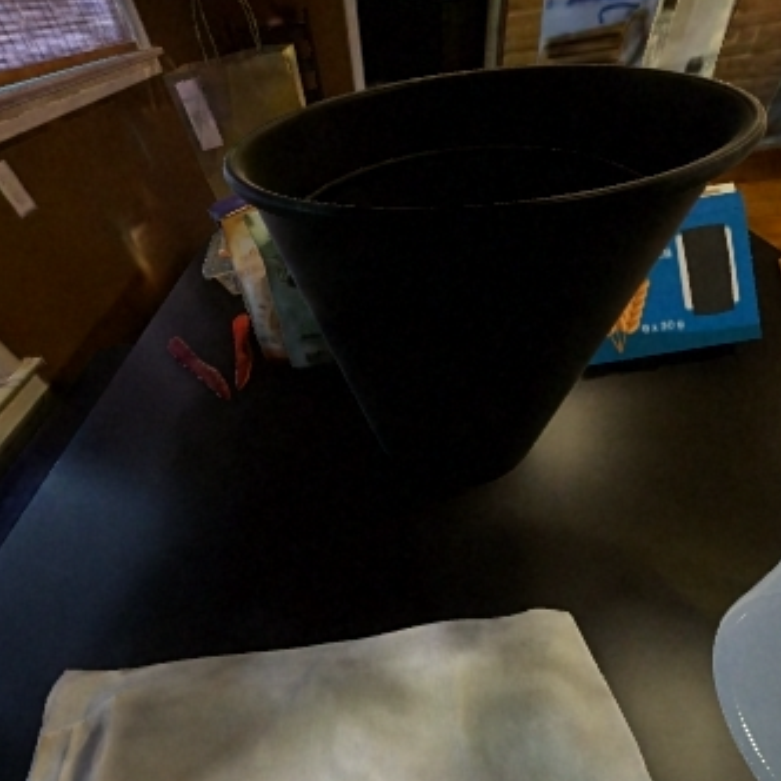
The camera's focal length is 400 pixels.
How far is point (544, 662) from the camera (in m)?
0.25
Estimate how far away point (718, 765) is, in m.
0.23
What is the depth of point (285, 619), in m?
0.31
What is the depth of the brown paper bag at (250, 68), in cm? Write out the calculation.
Real size ≈ 22.5 cm
Opposite edges: (174, 101), (293, 50)
Size in the image = sqrt((293 - 174)^2 + (101 - 50)^2) = 129 px
Depth = focal length * real size / size in the image = 400 * 22.5 / 129 = 69.8 cm
